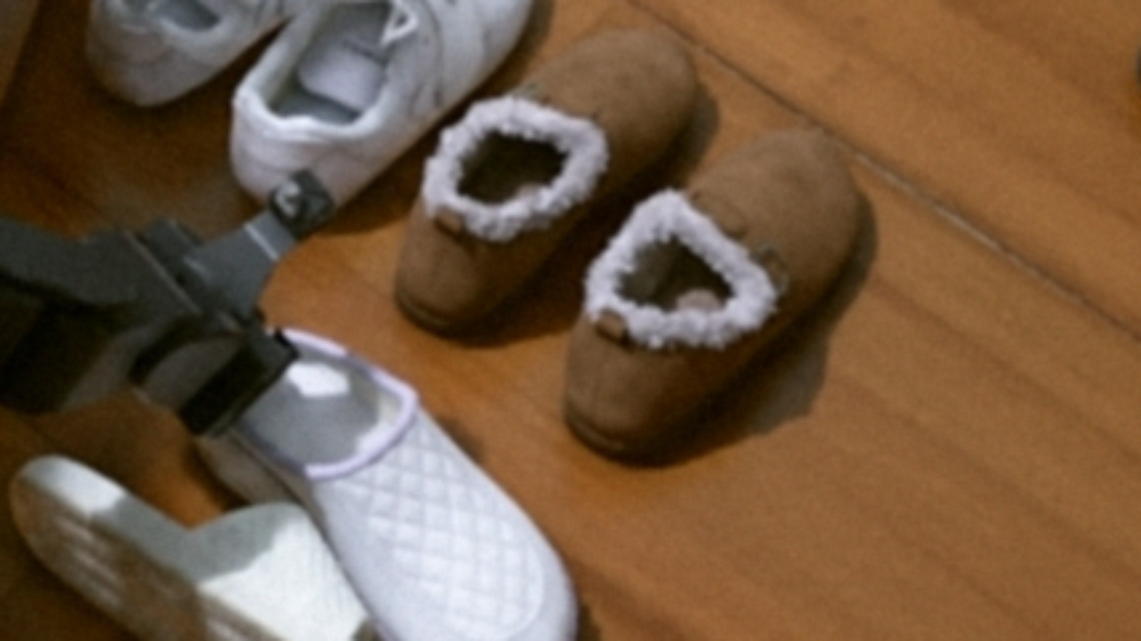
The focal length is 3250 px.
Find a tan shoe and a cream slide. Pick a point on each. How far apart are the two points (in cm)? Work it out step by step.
Tan shoe: pixel (573, 166), depth ≈ 182.5 cm
Cream slide: pixel (246, 629), depth ≈ 165.1 cm
Gap across the image ≈ 31.2 cm
Depth gap = 182.5 - 165.1 = 17.4 cm
Straight-line distance = √(gap across the image² + depth gap²) = √(31.2² + 17.4²) = 35.7 cm
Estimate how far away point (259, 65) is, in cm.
187.9
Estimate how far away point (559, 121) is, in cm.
182.4
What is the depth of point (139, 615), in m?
1.734
